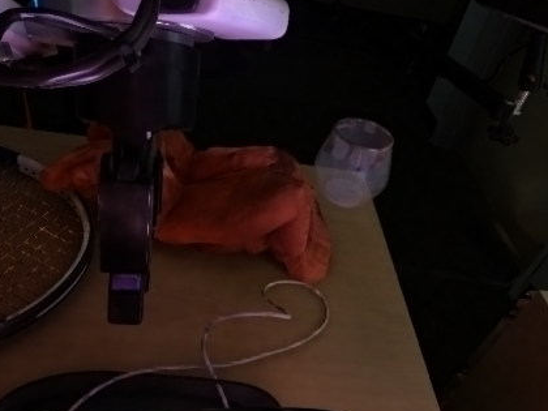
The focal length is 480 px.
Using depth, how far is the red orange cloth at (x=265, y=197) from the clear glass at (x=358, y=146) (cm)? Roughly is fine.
17 centimetres
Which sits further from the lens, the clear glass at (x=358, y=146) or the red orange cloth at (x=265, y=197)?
the clear glass
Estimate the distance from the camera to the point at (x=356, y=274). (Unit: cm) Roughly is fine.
56 centimetres
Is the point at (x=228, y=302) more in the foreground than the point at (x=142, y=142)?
no
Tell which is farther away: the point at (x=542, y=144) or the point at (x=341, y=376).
the point at (x=542, y=144)
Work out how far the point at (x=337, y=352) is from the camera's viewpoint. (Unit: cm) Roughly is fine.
47 centimetres
